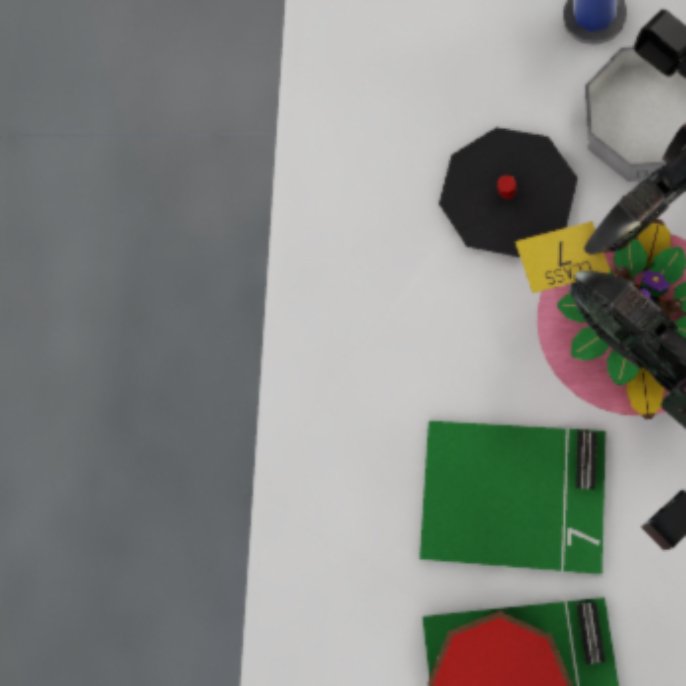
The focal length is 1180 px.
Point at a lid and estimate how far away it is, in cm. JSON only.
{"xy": [511, 182], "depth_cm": 135.2}
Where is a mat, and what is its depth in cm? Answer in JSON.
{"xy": [544, 497], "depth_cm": 128.1}
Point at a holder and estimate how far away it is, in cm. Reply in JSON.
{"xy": [584, 24], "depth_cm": 140.2}
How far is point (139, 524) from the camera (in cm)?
219.3
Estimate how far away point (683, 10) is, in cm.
140.3
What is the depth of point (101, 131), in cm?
242.4
